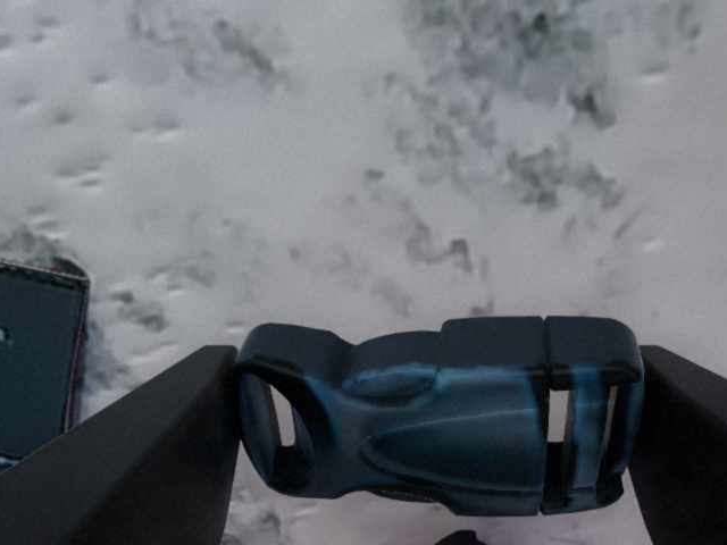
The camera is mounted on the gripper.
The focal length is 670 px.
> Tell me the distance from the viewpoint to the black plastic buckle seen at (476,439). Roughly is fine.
approximately 7 cm
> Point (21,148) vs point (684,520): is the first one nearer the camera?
no
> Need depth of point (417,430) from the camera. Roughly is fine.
approximately 7 cm
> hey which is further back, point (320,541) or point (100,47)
point (320,541)
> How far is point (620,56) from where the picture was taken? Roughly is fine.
approximately 9 cm
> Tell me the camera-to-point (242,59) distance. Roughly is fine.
approximately 9 cm
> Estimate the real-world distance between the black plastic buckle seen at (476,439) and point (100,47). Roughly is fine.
approximately 7 cm
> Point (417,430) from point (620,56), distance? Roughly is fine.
approximately 6 cm
